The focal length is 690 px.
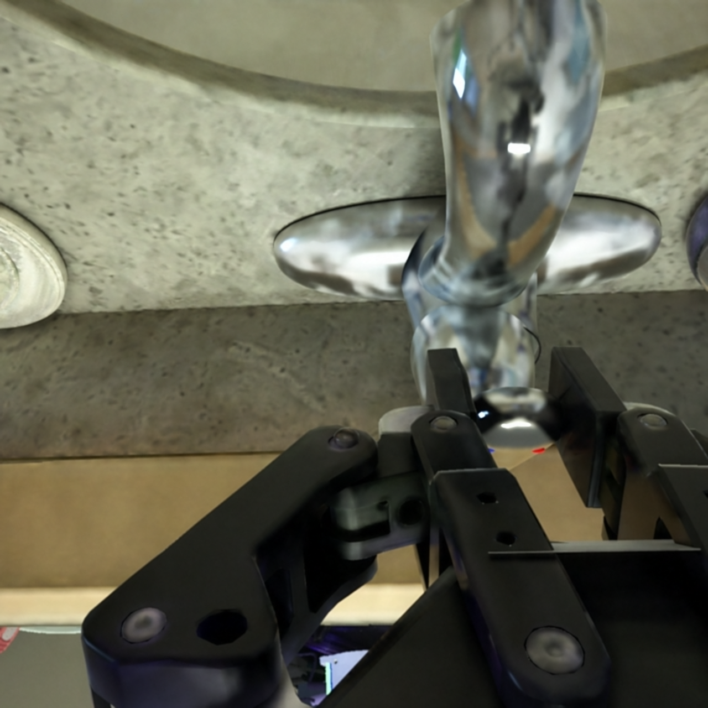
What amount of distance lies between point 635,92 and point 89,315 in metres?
0.261

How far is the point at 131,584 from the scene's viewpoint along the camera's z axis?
88mm

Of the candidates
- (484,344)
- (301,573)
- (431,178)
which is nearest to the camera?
(301,573)

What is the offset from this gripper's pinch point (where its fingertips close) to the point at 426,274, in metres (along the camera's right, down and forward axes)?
(-0.010, -0.036, 0.079)

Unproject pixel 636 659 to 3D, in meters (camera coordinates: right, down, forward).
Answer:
(0.031, 0.034, 0.076)

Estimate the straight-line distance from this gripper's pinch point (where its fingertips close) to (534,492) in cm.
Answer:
12.2

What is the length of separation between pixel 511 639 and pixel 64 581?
24.4 centimetres

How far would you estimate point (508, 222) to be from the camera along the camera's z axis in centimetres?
17.4

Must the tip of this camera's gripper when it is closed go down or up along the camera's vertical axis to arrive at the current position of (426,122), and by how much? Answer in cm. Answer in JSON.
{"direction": "up", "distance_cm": 9.1}

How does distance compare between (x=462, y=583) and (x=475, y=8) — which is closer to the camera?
(x=462, y=583)

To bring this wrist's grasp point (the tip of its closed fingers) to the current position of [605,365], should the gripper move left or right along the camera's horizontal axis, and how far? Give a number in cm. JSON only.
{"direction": "right", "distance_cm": 7.5}

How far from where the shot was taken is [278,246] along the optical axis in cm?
29.2

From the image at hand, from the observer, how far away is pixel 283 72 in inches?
10.88

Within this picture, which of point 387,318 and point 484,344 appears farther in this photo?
point 387,318

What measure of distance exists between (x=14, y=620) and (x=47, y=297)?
5.49 inches

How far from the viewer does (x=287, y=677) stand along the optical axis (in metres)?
0.085

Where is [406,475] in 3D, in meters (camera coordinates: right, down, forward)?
(0.009, 0.021, 0.120)

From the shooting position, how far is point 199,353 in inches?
12.79

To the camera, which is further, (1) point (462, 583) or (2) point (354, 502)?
(2) point (354, 502)

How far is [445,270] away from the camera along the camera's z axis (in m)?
0.220

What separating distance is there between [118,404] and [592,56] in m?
0.242

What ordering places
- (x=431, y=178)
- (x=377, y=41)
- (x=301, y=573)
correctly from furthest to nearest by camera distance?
(x=377, y=41)
(x=431, y=178)
(x=301, y=573)

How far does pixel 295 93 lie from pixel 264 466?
0.487 ft

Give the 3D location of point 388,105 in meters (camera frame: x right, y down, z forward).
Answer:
(0.013, -0.090, 0.250)

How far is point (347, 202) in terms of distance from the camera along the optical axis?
280 mm

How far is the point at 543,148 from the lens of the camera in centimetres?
15.8

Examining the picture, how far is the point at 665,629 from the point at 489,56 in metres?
0.121
